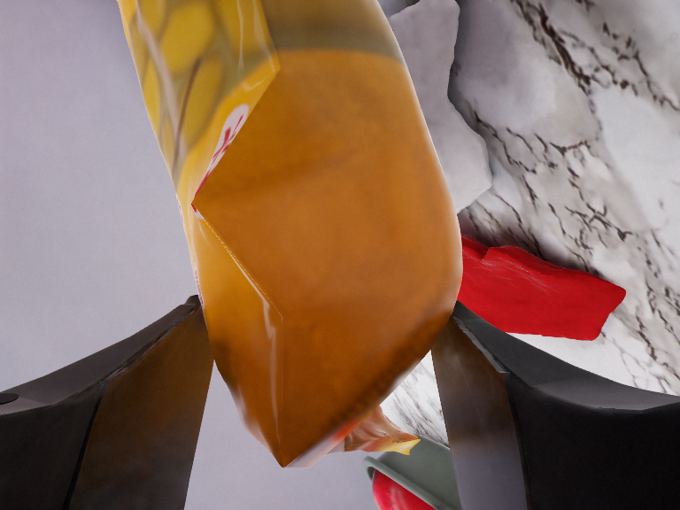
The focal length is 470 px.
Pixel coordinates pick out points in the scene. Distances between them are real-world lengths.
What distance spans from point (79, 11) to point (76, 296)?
27.6 centimetres

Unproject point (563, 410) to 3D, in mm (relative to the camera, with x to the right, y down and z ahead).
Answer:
(31, 21, 65)

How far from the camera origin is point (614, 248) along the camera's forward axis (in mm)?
196

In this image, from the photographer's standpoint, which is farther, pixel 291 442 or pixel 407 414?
pixel 407 414

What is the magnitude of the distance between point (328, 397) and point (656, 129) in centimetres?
14.4

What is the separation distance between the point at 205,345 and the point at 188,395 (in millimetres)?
19

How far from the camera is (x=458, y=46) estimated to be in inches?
7.77

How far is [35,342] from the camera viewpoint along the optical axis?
17.37 inches

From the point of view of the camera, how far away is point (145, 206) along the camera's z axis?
1.593 feet

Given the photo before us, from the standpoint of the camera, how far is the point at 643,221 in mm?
180

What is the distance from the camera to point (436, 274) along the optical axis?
0.358ft

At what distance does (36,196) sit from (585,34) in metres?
0.46

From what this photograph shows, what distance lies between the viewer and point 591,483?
5.8 centimetres

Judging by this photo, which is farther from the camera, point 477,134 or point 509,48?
point 477,134

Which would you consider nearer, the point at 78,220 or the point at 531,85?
the point at 531,85

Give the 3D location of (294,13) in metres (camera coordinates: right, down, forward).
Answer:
(-0.009, -0.049, 0.097)

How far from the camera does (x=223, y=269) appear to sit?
9.6cm
